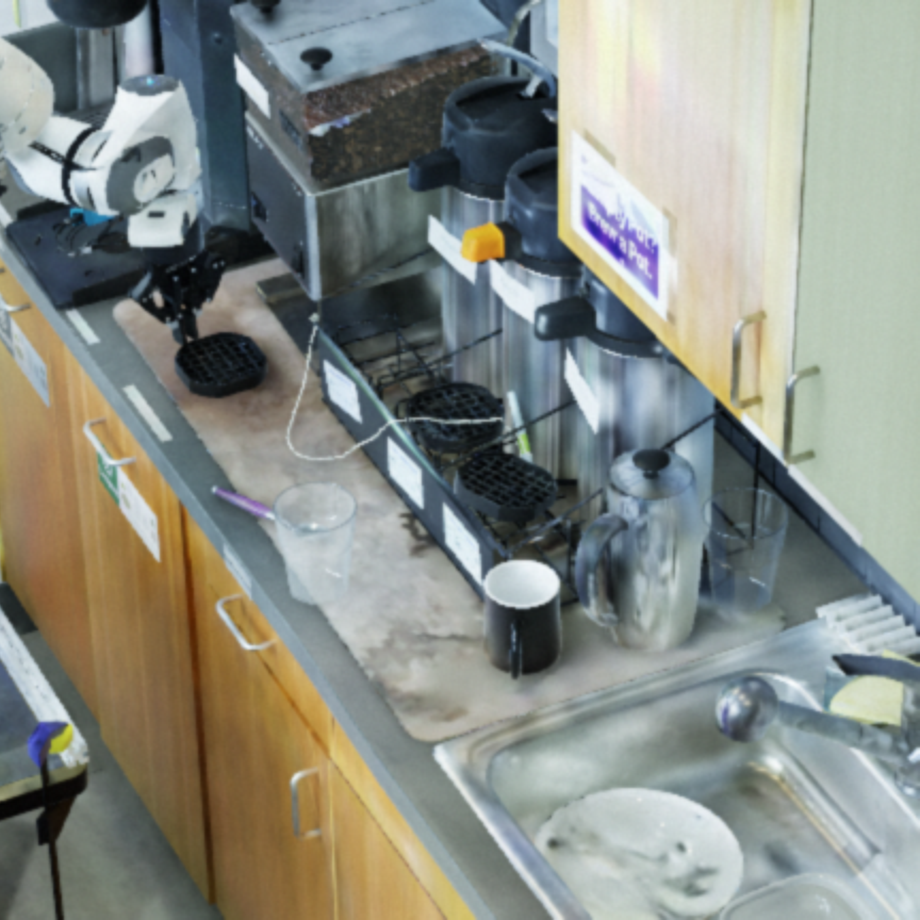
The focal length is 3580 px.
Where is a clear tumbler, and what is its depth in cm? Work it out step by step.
Location: (746, 578)
Edges: (744, 488), (744, 612)
Apparent span = 612 - 488 = 124 px
True span ≈ 13.7 cm
Depth = focal length * true span / apparent span = 3580 * 13.7 / 124 = 395.5 cm
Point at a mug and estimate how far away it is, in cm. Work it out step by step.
Location: (527, 586)
Edges: (522, 560), (522, 675)
Apparent span = 675 - 560 = 115 px
True span ≈ 12.5 cm
Depth = focal length * true span / apparent span = 3580 * 12.5 / 115 = 389.1 cm
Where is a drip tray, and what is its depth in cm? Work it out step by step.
Location: (473, 497)
Edges: (460, 466), (549, 506)
Apparent span = sqrt((549 - 460)^2 + (506 - 466)^2) = 98 px
True span ≈ 11.0 cm
Depth = focal length * true span / apparent span = 3580 * 11.0 / 98 = 401.8 cm
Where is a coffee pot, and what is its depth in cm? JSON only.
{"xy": [650, 546], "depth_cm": 381.1}
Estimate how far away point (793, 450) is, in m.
3.371
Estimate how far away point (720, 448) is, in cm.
420.6
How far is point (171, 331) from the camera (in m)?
4.475
